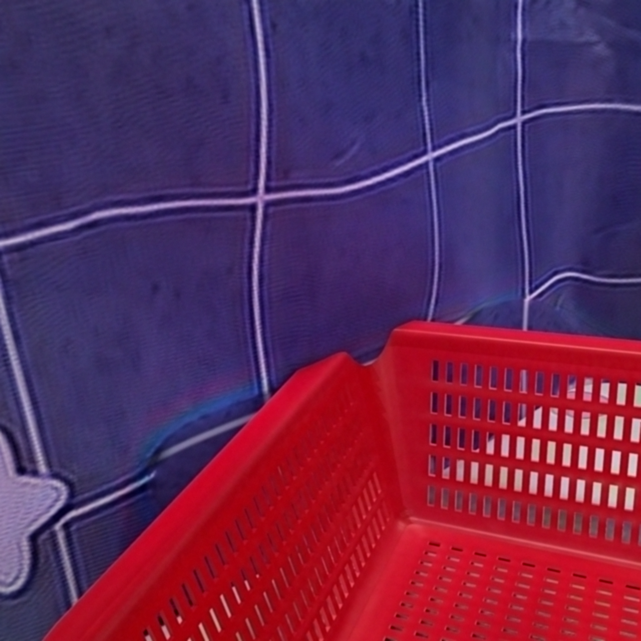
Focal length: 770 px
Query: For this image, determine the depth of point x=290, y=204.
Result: ~0.316 m
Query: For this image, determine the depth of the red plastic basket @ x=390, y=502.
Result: ~0.403 m
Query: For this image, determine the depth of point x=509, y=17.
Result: ~0.422 m
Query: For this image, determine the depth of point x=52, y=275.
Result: ~0.273 m
